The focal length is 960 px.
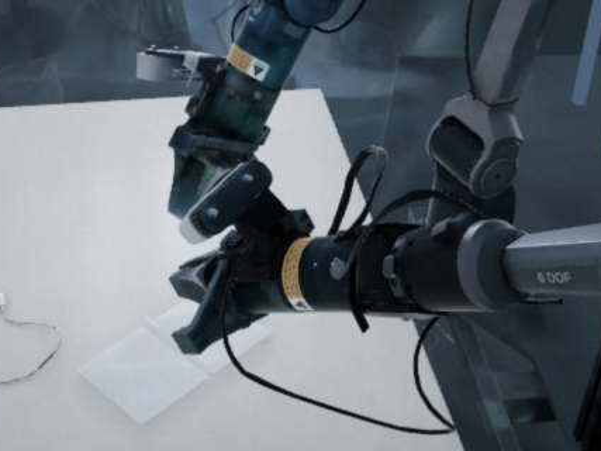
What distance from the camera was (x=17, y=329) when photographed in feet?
3.404

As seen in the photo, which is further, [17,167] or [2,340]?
[17,167]

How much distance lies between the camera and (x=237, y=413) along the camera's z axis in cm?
95.1

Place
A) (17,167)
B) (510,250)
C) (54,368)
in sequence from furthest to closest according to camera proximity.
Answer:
(17,167) → (54,368) → (510,250)

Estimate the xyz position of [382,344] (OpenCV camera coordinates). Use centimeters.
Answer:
(8.8, 12.8, 103.3)

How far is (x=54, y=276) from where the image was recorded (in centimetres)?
110.7

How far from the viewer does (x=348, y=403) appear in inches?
37.99

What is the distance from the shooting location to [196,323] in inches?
28.23

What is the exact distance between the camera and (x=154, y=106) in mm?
1416

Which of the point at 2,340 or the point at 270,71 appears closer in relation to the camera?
the point at 270,71

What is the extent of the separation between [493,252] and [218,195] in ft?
0.722

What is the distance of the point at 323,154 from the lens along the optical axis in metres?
1.327

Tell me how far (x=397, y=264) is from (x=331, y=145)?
728 mm

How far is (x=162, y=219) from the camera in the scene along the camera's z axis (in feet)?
3.935

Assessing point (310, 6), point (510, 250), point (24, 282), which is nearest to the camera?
point (510, 250)

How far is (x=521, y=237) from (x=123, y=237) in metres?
0.687

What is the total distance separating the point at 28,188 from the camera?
1.244 meters

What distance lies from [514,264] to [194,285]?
321 mm

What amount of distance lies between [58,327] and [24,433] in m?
0.146

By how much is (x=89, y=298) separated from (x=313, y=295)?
1.518ft

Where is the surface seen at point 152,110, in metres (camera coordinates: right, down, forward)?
(-0.216, -0.167, 1.406)

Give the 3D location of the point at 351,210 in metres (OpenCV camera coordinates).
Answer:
(0.065, -0.019, 1.225)

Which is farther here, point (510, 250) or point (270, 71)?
point (270, 71)
